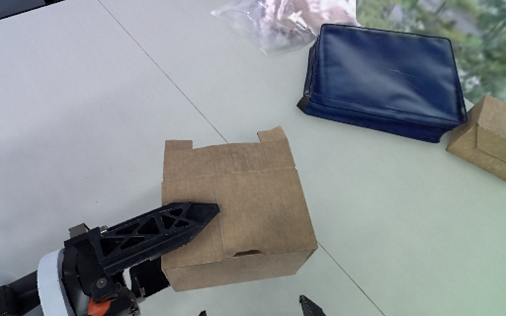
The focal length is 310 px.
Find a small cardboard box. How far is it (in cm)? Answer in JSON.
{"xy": [260, 192], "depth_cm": 22.6}
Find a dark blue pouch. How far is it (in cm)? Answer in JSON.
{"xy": [379, 78], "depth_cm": 45.8}
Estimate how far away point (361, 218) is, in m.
0.395
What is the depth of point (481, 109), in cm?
42.0
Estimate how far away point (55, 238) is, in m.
0.349
